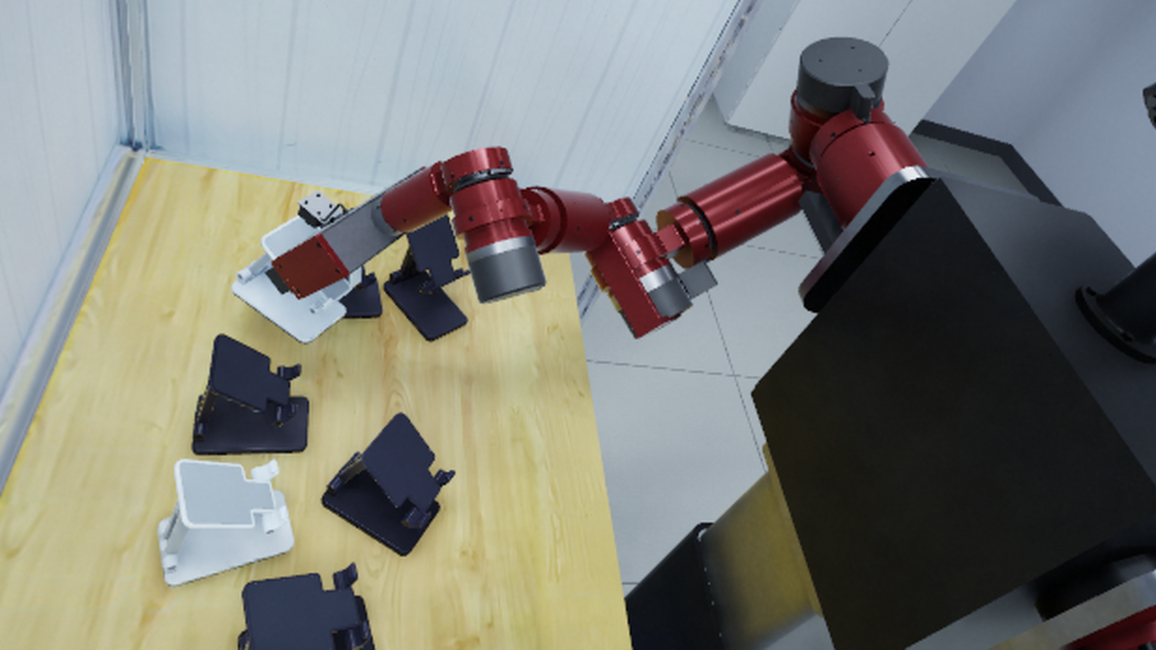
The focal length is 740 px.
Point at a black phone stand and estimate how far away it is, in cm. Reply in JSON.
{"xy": [392, 484], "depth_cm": 71.7}
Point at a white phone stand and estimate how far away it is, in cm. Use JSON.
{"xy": [208, 506], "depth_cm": 63.6}
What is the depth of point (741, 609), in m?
0.78
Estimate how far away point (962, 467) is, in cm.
53.5
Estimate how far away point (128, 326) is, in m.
0.83
